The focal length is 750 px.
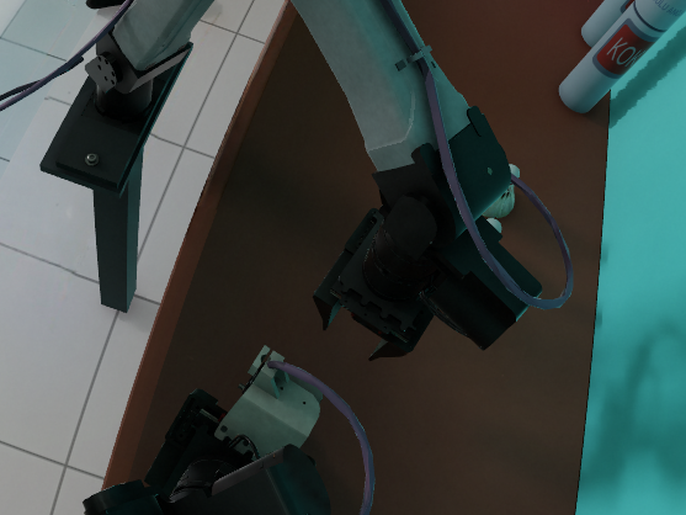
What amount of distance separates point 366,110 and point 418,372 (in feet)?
1.307

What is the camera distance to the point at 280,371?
55.2 cm

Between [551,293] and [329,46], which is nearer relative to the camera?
[329,46]

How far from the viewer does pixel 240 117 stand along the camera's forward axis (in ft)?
2.901

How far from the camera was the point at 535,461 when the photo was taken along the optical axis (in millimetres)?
800

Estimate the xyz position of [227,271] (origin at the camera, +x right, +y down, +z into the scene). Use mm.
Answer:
(-124, 15, 797)

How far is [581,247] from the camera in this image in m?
0.942

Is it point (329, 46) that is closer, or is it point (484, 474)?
point (329, 46)

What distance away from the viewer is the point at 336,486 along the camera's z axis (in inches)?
28.85

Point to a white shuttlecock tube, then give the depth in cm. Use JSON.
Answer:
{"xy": [617, 42], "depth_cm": 91.3}

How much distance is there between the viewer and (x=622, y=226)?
2.989 ft

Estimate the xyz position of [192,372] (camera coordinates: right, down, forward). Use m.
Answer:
(-0.152, 0.114, 0.742)

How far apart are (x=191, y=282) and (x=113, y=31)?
269mm

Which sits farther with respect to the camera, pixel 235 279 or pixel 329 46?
pixel 235 279

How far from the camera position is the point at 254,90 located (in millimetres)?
904

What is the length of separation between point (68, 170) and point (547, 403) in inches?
23.48

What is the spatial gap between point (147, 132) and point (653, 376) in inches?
24.05

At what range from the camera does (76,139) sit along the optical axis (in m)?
0.780
